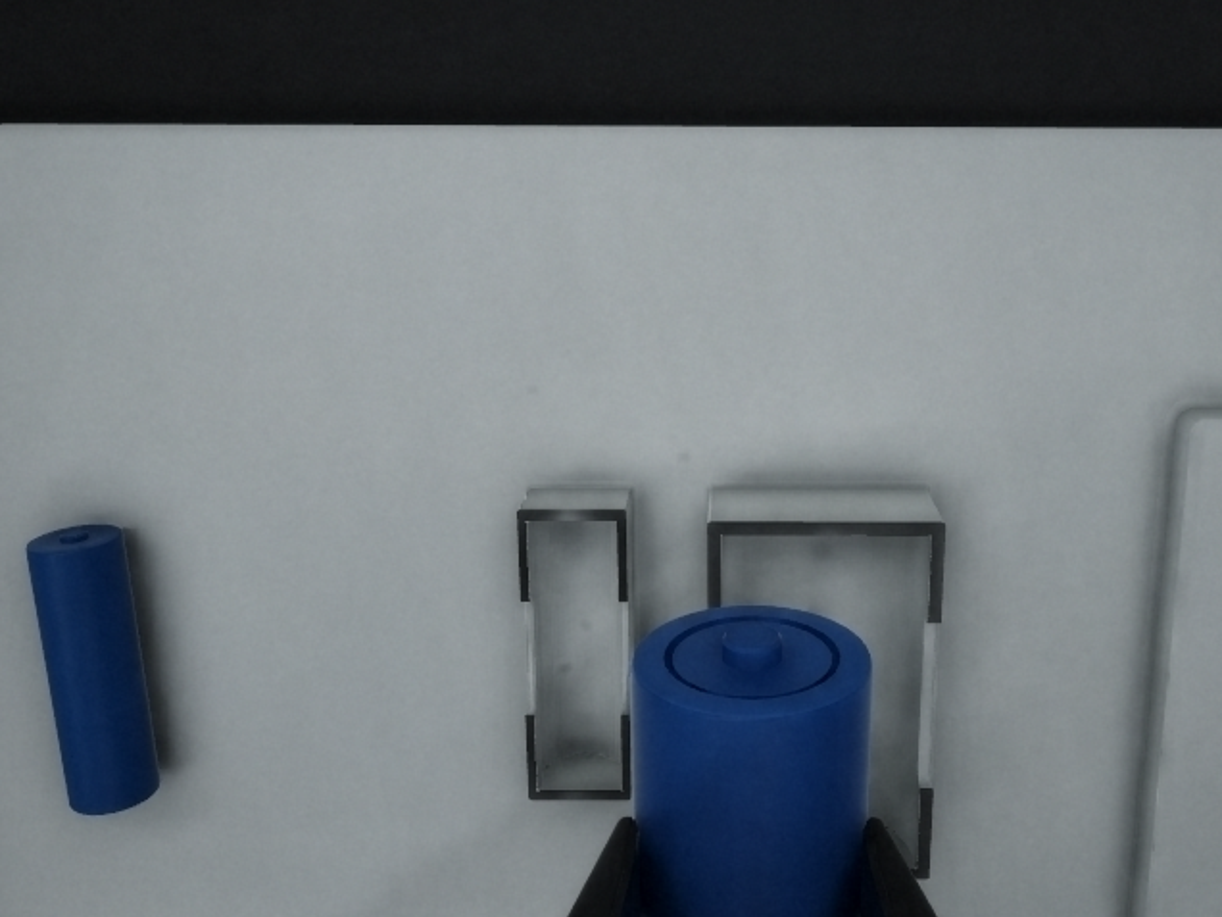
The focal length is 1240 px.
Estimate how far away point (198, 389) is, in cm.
21.6
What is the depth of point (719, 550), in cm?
20.3
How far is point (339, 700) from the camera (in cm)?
23.1
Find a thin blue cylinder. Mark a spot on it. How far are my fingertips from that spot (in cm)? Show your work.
Where the fingertips would meet: pixel (758, 855), depth ≈ 17.7 cm
Thin blue cylinder: pixel (93, 677), depth ≈ 21.4 cm
Forward = object depth - fingertip depth = 21.4 - 17.7 = 3.7 cm
Right of the fingertips ≈ -11.4 cm
Down from the fingertips ≈ -1.7 cm
Total distance = sqrt(forward^2 + right^2 + down^2) = sqrt(3.7^2 + (-11.4)^2 + (-1.7)^2) = 12.1 cm
